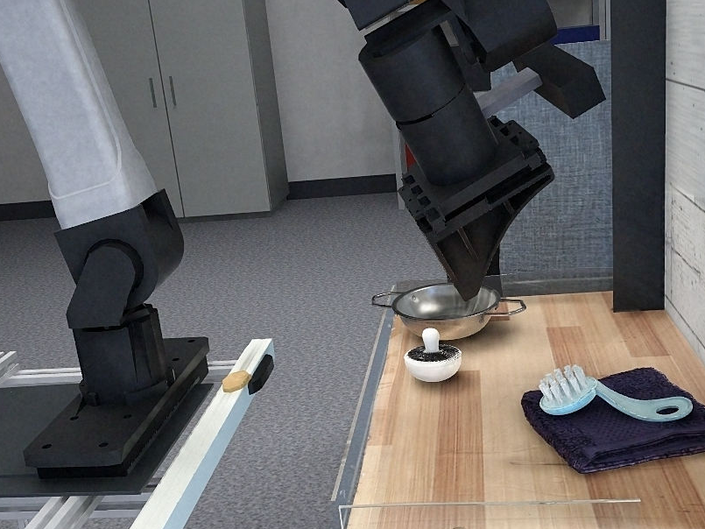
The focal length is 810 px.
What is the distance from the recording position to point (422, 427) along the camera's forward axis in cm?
57.3

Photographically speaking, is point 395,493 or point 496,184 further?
point 496,184

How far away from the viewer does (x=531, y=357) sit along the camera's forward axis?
0.668 metres

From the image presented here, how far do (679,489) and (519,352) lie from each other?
225 mm

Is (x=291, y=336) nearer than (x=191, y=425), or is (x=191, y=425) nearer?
(x=191, y=425)

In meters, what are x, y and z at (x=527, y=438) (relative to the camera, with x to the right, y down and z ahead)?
(0.117, 0.116, 0.543)

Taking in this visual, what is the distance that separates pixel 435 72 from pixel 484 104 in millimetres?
57

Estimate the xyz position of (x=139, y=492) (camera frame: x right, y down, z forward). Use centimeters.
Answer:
(-13.7, 14.7, 52.6)

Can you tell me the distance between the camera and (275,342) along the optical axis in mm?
2441

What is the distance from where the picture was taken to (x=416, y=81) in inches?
20.49

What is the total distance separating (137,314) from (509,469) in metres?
0.287

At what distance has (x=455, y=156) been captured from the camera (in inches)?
21.68

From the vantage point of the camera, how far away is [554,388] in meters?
0.537

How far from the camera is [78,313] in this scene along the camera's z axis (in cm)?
56.9

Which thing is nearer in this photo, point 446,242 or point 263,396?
point 446,242

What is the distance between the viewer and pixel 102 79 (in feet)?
1.853

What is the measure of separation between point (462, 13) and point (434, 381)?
0.279 meters
